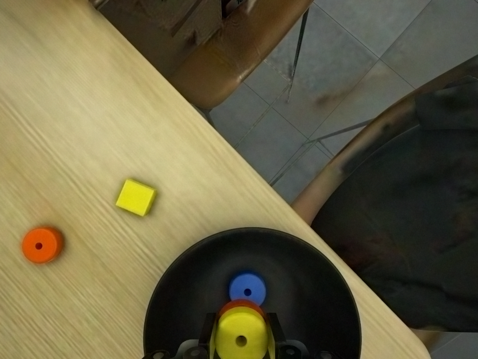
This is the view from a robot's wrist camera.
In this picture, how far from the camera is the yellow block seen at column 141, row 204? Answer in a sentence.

In this image, the depth of the yellow block seen at column 141, row 204 is roughly 0.240 meters.

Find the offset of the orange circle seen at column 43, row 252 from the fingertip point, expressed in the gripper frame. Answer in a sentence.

To bring the fingertips to the orange circle seen at column 43, row 252, the gripper must move 0.203 meters left, 0.036 meters up and 0.064 meters forward.

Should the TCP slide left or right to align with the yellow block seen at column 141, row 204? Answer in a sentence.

Relative to the gripper, the yellow block seen at column 141, row 204 is on the left.

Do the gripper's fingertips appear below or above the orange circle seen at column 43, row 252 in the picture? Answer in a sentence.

The gripper's fingertips appear below the orange circle seen at column 43, row 252 in the picture.

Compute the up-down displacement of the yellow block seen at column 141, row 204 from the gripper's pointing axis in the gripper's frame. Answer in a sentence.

In the end effector frame, the vertical misalignment between the approach axis and the yellow block seen at column 141, row 204 is 0.085 meters up.

